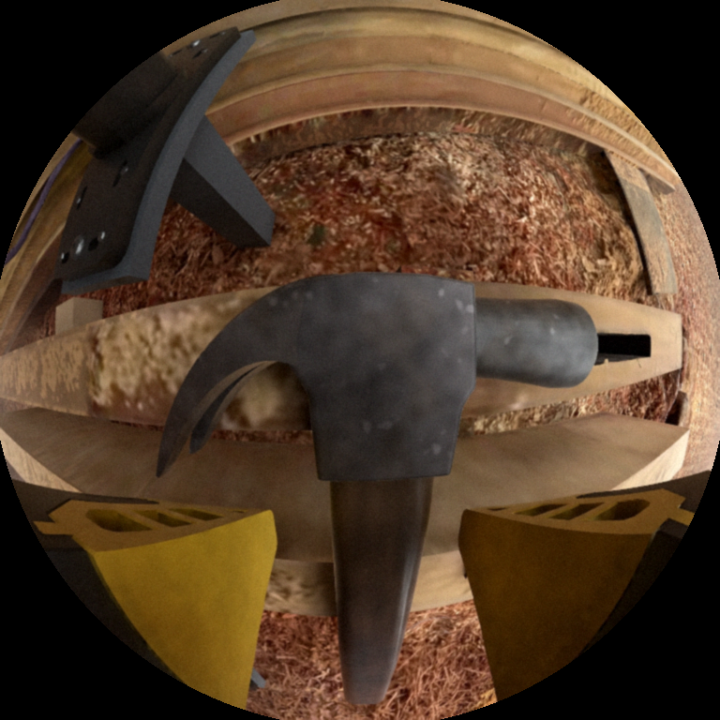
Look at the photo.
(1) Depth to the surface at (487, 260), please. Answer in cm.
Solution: 26.0
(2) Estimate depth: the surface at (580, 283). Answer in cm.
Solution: 26.1
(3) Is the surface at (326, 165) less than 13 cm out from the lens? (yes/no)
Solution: No.
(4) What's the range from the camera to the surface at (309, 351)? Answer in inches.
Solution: 1.9
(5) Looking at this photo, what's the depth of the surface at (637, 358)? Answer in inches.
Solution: 3.2
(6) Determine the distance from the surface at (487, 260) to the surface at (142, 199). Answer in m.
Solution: 0.317
